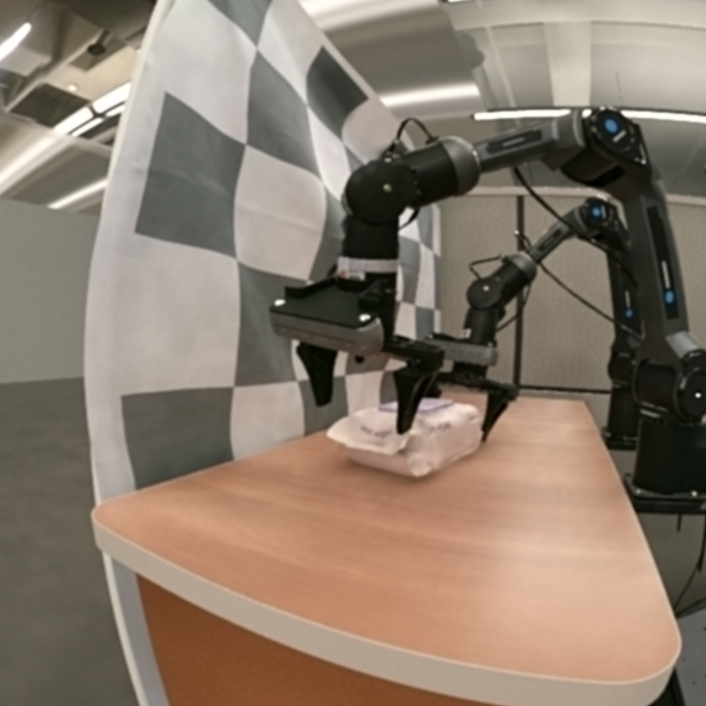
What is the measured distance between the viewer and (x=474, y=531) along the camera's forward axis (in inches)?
13.44

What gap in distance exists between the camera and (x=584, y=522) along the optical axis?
0.34m

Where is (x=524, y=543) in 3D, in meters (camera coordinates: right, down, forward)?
(0.134, 0.151, 0.311)

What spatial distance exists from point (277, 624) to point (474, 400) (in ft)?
3.19

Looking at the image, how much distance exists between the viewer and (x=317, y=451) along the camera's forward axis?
1.948ft

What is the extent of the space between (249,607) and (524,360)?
3.698 feet

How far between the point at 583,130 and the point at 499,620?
43.2cm

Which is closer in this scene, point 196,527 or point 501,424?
point 196,527

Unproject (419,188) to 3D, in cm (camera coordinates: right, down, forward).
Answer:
(5.9, -15.0, 38.5)

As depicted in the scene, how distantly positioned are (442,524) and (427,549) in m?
0.05

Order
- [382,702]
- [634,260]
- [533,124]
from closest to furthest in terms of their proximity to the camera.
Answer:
[382,702], [533,124], [634,260]

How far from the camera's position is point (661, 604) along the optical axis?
199 millimetres

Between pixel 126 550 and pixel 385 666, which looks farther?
pixel 126 550

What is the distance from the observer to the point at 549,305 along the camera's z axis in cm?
117.6

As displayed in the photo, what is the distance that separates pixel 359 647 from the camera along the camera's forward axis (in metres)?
0.20

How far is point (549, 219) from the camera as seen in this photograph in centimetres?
116.6

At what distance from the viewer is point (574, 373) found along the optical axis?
115.2 cm
